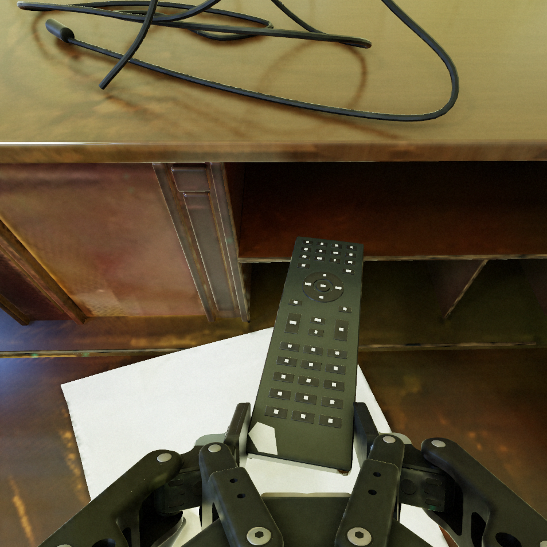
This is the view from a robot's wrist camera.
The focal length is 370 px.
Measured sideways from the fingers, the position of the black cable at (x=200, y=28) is 66mm left.
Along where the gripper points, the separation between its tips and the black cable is 77mm.
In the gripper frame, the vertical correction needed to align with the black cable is 237mm up.
